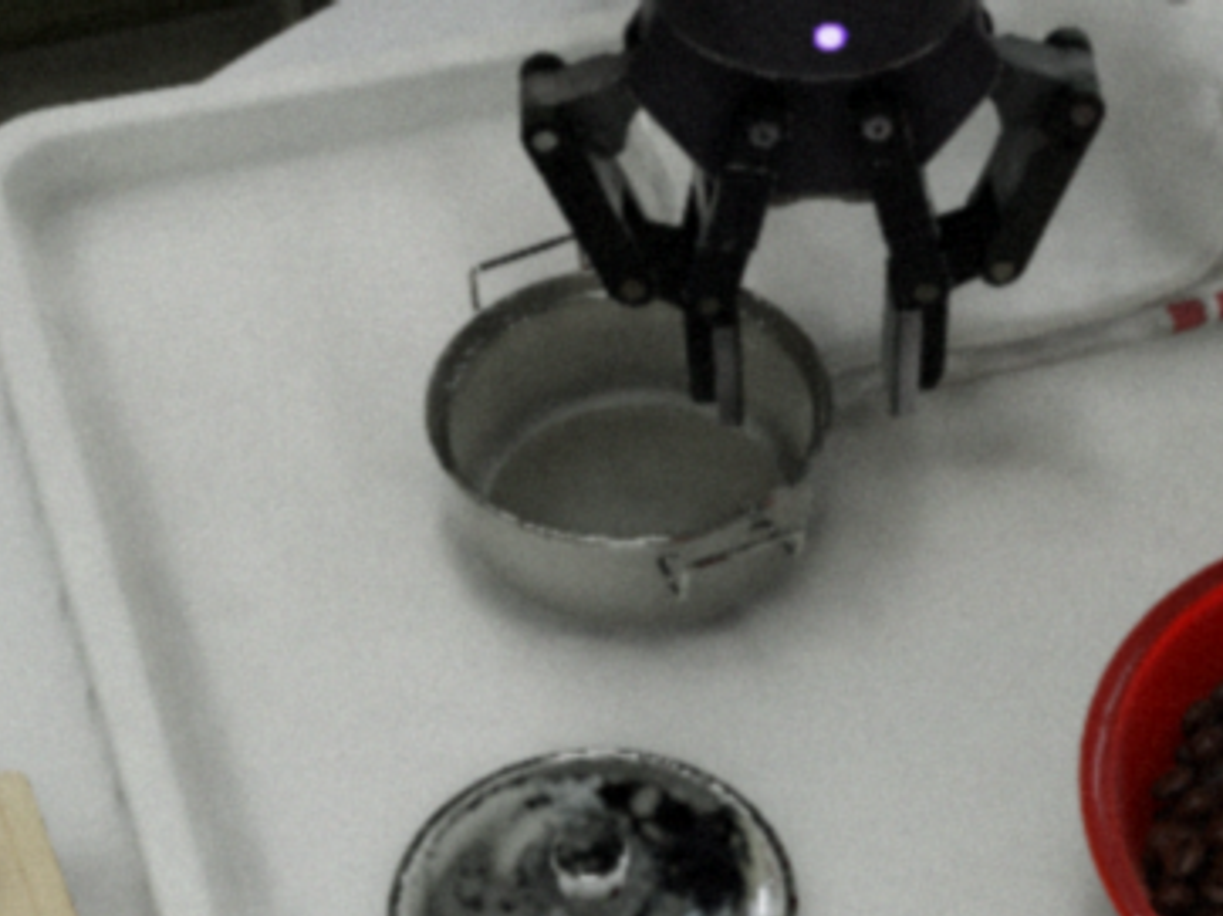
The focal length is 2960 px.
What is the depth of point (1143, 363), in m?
0.804
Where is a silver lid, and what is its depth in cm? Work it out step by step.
Location: (609, 890)
Opposite edges: (385, 914), (796, 914)
Size in the image = 796 - 385 = 411 px
Physical size ≈ 9.3 cm
Distance = focal length * physical size / size in the image = 2960 * 9.3 / 411 = 67.0 cm
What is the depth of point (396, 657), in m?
0.724
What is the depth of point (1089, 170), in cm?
82.6
